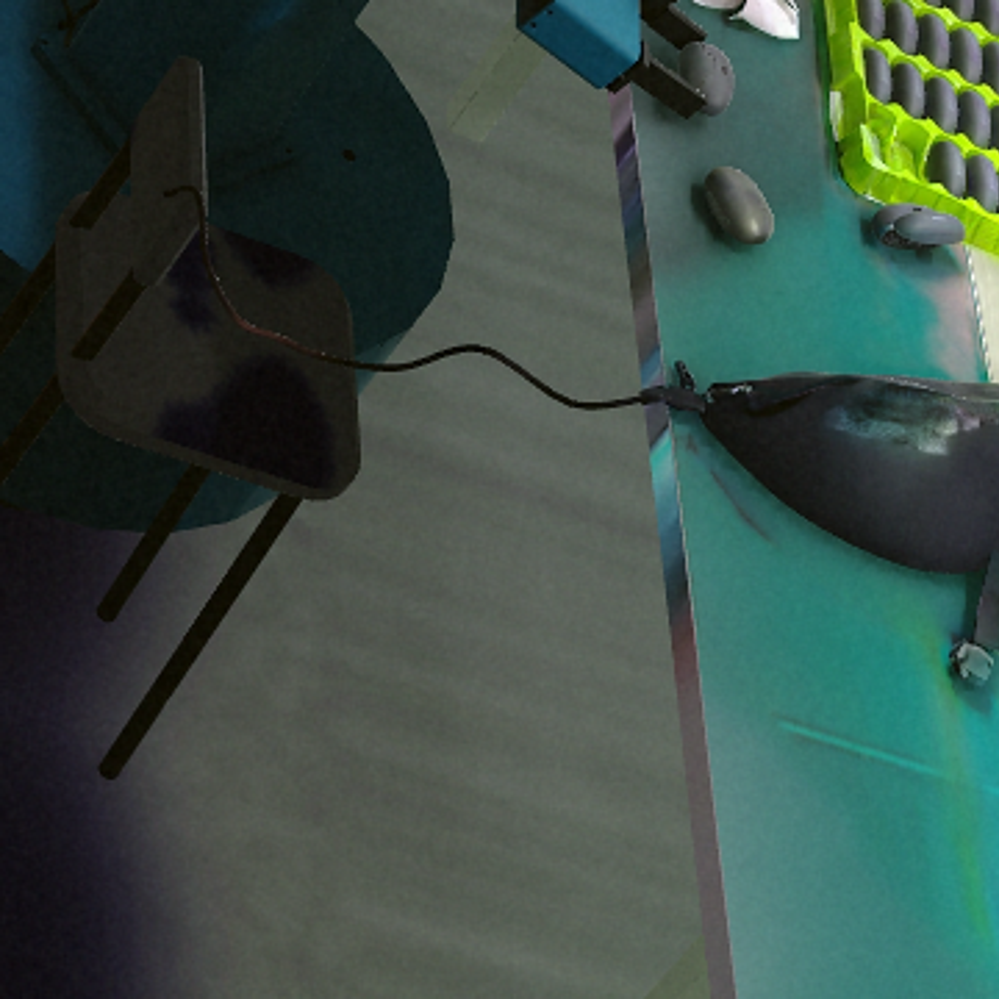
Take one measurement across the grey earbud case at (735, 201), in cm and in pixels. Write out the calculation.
Physical span ≈ 6.7 cm
Opposite edges: (714, 169), (762, 241)
Apparent span = sqrt((762 - 714)^2 + (241 - 169)^2) = 87 px
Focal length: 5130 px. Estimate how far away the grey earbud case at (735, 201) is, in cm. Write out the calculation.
Depth = focal length * physical span / apparent span = 5130 * 6.7 / 87 = 395.1 cm
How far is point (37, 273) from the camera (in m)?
3.963
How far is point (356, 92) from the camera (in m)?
4.465
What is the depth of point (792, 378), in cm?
365.9
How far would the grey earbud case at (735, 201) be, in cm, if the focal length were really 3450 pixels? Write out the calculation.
Depth = focal length * physical span / apparent span = 3450 * 6.7 / 87 = 265.7 cm
